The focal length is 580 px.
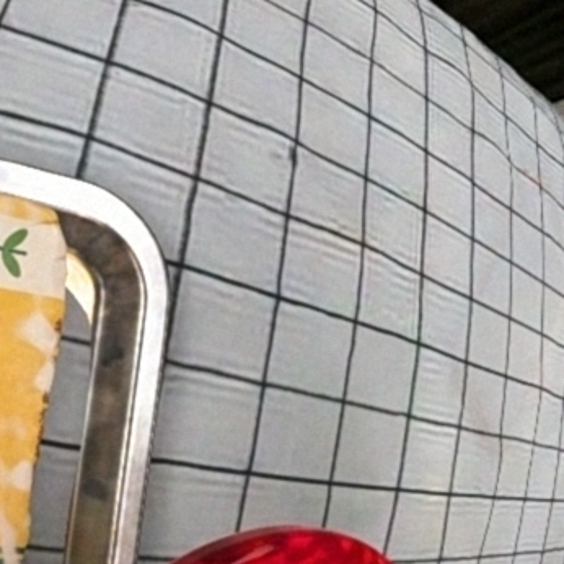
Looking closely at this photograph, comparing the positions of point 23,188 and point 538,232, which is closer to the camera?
point 23,188

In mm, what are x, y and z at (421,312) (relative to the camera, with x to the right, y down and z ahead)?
(76, 15, 311)

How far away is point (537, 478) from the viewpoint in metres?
0.377

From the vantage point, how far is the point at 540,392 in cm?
38.3

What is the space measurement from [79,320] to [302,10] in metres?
0.206

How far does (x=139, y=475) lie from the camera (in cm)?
18.7

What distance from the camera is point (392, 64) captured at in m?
0.332

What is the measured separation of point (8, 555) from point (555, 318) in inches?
15.61

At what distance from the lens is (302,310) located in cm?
26.1

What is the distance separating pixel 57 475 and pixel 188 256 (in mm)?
98

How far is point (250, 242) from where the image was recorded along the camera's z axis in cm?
24.9

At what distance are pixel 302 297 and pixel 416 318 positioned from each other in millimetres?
79

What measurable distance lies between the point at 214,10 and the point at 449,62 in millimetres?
182

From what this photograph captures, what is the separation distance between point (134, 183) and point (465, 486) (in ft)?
0.817

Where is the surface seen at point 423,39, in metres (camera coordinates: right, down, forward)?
(0.098, -0.158, 0.359)

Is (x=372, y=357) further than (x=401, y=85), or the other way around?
(x=401, y=85)

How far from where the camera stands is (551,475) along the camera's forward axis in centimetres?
39.2

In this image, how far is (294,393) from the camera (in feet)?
0.823

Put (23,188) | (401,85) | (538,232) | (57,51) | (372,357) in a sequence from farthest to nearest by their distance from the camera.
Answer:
(538,232) > (401,85) > (372,357) > (57,51) > (23,188)

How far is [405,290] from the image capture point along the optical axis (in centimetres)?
30.5

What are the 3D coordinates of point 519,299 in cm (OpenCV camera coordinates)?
(16.4, 0.9, 38.1)

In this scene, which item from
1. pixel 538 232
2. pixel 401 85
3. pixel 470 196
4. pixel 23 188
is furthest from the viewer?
pixel 538 232
